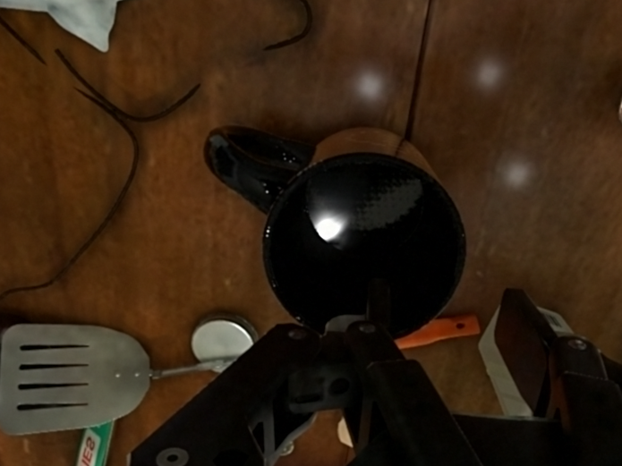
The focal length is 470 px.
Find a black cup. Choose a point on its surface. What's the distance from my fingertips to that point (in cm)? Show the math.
Where the fingertips would meet: pixel (442, 305), depth ≈ 17.2 cm
Black cup: pixel (362, 198), depth ≈ 26.9 cm
Ahead = object depth − fingertip depth = 26.9 − 17.2 = 9.7 cm
Right of the fingertips ≈ -2.7 cm
Down from the fingertips ≈ -6.1 cm
Distance = √(ahead² + right² + down²) = √(9.7² + (-2.7)² + (-6.1)²) = 11.8 cm
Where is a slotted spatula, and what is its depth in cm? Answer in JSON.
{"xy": [115, 383], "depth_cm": 30.8}
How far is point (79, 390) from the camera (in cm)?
30.1
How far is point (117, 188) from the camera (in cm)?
27.7
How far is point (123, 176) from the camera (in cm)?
27.4
